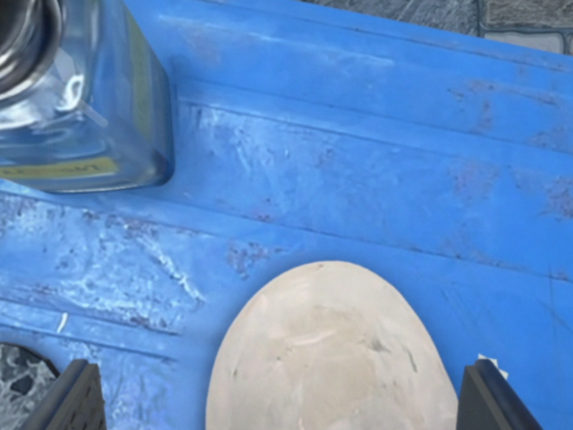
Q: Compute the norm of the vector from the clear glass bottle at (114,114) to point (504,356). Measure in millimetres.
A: 173 millimetres
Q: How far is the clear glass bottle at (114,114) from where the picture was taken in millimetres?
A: 133 millimetres
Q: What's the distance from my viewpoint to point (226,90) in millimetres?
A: 215 millimetres
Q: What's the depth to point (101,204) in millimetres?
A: 209 millimetres
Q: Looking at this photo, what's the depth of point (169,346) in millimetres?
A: 204 millimetres
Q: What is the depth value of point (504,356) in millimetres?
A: 204 millimetres
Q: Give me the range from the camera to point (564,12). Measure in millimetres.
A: 740 millimetres
